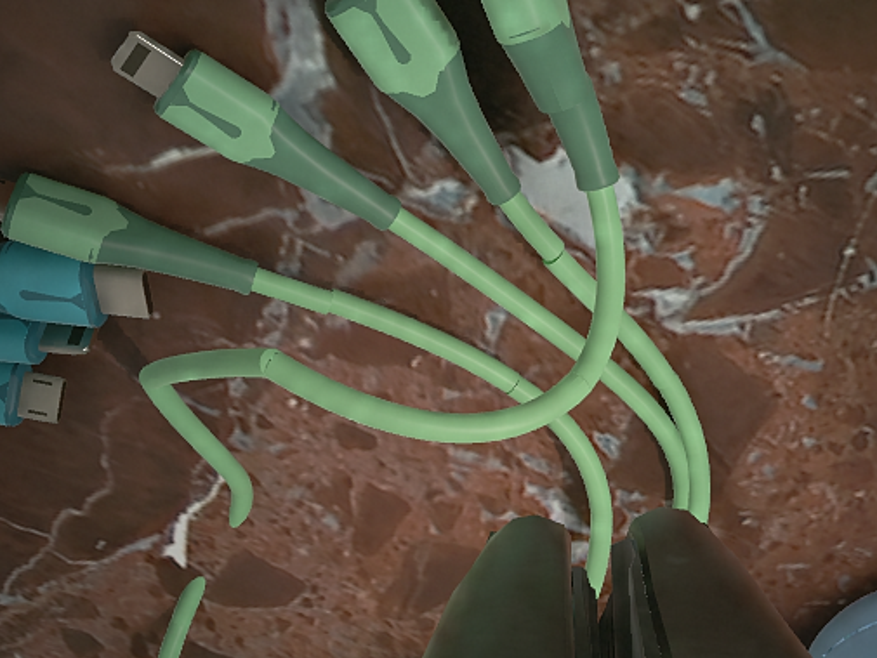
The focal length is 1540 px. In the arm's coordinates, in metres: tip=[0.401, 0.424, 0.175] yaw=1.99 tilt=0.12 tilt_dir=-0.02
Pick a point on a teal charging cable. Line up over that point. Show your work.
Teal charging cable: at (7, 311)
Where the gripper would land: above the image
Offset right in the image: about -0.084 m
Offset up in the image: about -0.068 m
Image right, in the arm's axes = (cos(yaw), sin(yaw)) = (cos(1.99), sin(1.99)) = (-0.407, 0.913)
Image up, in the arm's axes = (-sin(yaw), cos(yaw)) = (-0.913, -0.407)
Move = offset right * image right + offset up * image up = -0.084 * (-0.407, 0.913) + (-0.068) * (-0.913, -0.407) = (0.096, -0.049) m
Target = tip + move = (0.401, 0.424) + (0.096, -0.049) = (0.497, 0.375) m
Length of the move = sqrt(0.096^2 + (-0.049)^2) = 0.108 m
Lined up before moving (within 0.02 m)? 0.108 >= 0.02, so no
